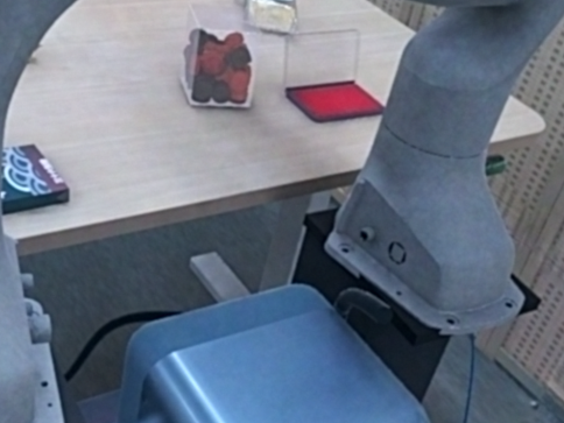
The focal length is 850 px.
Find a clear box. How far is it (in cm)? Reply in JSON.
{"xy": [217, 30], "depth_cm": 106.5}
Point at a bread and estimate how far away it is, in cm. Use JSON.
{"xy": [274, 5], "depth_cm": 134.5}
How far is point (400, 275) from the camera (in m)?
0.86
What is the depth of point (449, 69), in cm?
77.8
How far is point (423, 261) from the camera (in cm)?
83.0
